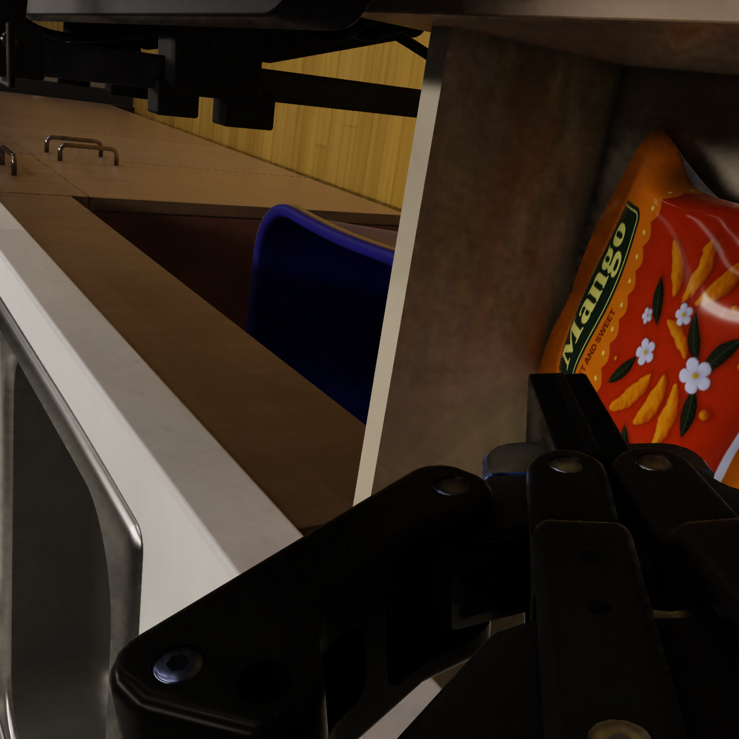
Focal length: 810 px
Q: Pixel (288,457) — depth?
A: 0.481 meters
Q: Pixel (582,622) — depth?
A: 0.083 meters
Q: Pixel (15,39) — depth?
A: 0.355 meters
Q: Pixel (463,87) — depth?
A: 0.306 meters
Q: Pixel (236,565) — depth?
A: 0.314 meters
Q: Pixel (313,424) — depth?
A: 0.532 meters
